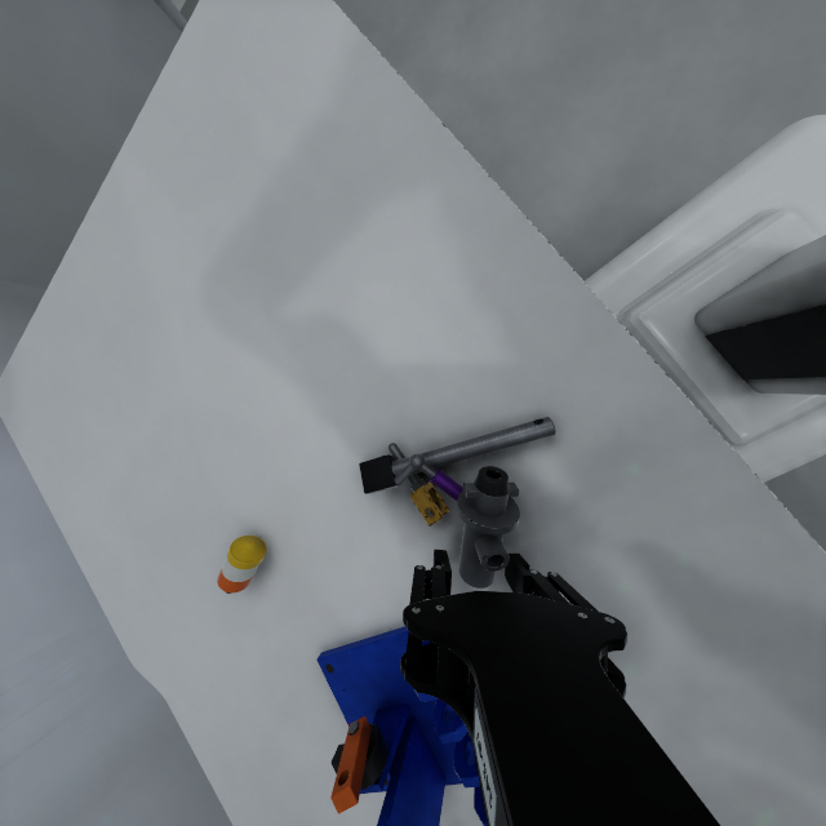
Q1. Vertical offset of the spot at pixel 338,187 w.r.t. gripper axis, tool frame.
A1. Up 26.5 cm

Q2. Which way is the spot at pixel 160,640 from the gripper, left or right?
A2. Left

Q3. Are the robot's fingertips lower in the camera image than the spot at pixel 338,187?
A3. Yes

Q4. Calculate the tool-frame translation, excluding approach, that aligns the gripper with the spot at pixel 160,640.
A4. Left 32.2 cm / down 15.1 cm

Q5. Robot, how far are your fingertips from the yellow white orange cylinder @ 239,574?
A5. About 19.6 cm

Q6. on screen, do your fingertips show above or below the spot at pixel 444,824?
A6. Above

